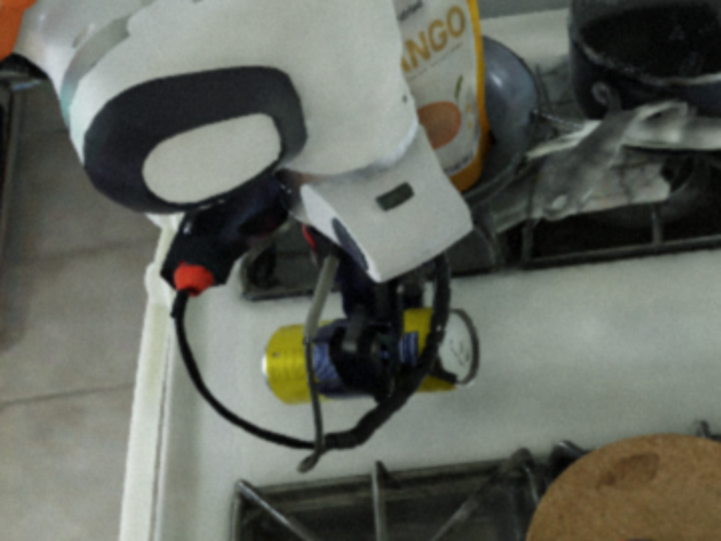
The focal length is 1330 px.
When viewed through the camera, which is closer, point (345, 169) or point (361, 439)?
point (345, 169)

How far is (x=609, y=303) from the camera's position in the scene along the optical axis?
100.4 cm

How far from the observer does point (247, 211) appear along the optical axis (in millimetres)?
775

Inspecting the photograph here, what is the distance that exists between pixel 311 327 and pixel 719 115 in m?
0.416

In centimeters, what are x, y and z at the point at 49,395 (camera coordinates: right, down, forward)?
(-50.7, 20.5, 219.8)

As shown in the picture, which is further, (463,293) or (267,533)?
(463,293)

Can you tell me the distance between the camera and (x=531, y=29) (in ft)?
3.943

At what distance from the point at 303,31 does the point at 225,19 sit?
0.038m

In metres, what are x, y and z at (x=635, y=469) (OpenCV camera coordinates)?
(0.180, 0.130, 0.858)

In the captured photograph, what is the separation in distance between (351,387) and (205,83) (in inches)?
10.10

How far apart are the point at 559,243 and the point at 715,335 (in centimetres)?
16.3

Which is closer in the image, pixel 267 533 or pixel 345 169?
pixel 345 169

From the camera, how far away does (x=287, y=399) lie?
0.935 metres

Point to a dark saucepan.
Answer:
(627, 103)

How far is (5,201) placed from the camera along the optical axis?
250.6 cm

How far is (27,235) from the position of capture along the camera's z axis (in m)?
2.440

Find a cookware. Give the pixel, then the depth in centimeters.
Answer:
[677, 35], 98.4 centimeters

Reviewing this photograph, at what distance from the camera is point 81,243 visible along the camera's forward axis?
2.406 m

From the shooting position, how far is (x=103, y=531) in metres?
2.015
